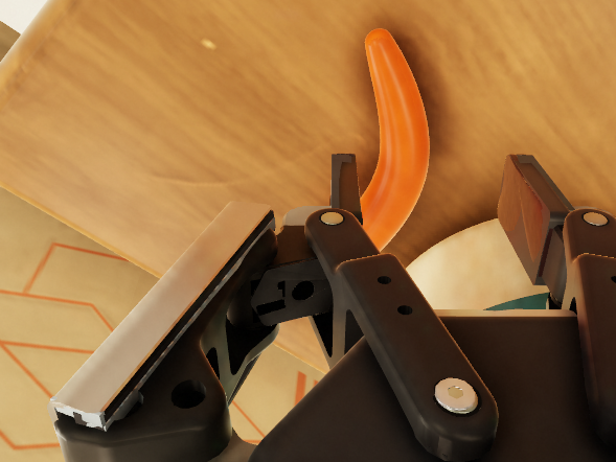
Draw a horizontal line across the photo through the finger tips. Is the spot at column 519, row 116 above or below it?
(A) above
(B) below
A

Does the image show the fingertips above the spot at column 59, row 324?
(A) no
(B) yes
B

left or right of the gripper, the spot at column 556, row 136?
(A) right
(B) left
A

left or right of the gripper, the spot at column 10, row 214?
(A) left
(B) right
A

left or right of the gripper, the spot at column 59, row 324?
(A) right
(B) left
B

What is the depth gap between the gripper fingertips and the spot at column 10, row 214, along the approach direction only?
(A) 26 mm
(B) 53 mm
B

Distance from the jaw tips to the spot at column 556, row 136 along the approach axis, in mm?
18 mm

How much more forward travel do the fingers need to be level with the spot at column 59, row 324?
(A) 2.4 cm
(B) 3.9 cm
A

